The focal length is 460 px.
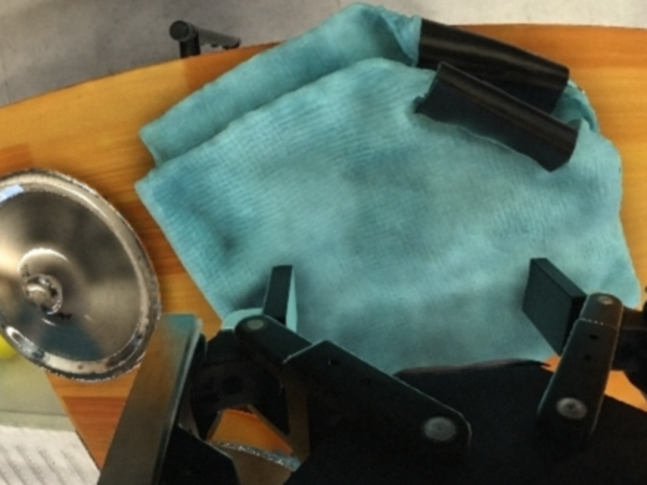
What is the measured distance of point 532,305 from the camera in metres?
0.150

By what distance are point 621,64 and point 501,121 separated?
0.244 ft

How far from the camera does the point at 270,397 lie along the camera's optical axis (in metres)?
0.117

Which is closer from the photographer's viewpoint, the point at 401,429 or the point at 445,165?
the point at 401,429

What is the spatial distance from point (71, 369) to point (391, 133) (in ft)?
0.563

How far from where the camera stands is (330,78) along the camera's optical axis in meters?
0.124

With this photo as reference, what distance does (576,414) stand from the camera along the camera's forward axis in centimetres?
7.0

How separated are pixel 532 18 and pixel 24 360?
805 millimetres

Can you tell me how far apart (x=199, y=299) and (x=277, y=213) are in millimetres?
52

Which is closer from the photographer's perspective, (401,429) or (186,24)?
(401,429)

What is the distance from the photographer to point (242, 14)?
2.088ft

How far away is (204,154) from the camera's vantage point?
13.5 centimetres

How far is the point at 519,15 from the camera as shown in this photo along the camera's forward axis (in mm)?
635

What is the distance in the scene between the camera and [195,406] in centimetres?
10.9

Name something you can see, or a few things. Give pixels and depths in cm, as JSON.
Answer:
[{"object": "silver pot lid", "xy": [37, 223], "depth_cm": 15.7}, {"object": "black bar handle", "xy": [192, 36], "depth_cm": 27.7}]

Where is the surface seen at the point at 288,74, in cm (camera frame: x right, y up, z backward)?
(-1.1, 5.2, -13.6)

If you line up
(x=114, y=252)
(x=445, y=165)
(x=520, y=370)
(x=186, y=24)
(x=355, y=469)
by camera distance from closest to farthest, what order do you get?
1. (x=355, y=469)
2. (x=520, y=370)
3. (x=445, y=165)
4. (x=114, y=252)
5. (x=186, y=24)

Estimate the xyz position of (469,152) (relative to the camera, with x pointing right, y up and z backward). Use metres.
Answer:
(0.045, 0.028, -0.135)
